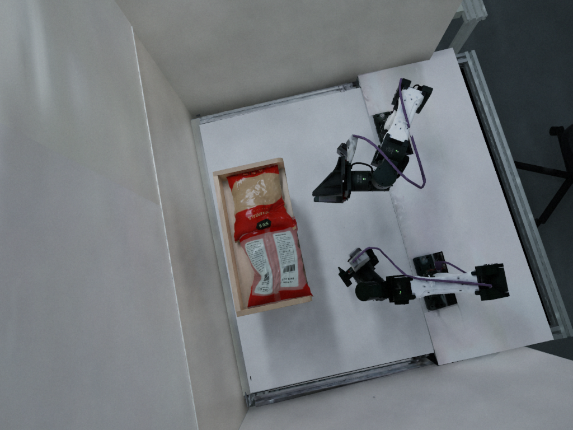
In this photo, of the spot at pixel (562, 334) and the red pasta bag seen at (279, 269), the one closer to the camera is the red pasta bag seen at (279, 269).
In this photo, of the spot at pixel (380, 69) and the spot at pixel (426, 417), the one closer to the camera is the spot at pixel (426, 417).
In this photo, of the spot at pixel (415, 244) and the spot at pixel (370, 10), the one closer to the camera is the spot at pixel (370, 10).
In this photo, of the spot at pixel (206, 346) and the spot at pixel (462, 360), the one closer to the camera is the spot at pixel (206, 346).
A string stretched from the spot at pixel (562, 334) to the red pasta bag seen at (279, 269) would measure 1.1 m.
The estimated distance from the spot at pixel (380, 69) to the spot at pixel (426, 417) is 1.3 m.
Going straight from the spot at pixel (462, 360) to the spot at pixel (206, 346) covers 0.9 m.
